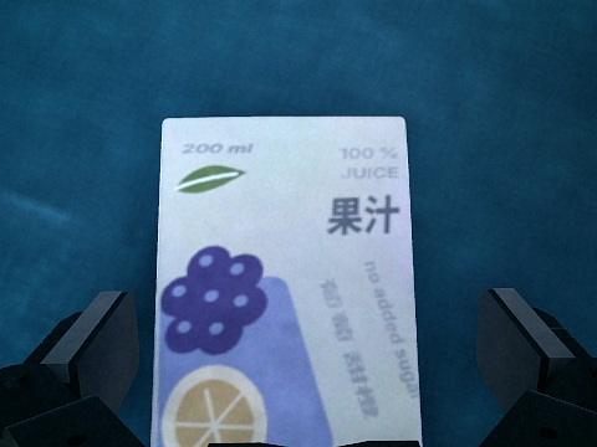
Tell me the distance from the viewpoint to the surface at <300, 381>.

Around 13.5 centimeters.

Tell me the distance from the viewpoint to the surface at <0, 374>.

Around 10.0 centimeters.

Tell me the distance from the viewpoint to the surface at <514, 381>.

Around 12.1 centimeters.

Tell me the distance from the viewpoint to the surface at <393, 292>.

Around 14.0 centimeters.

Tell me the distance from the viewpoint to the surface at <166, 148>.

Around 14.8 centimeters.

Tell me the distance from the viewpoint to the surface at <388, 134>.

Around 14.8 centimeters.

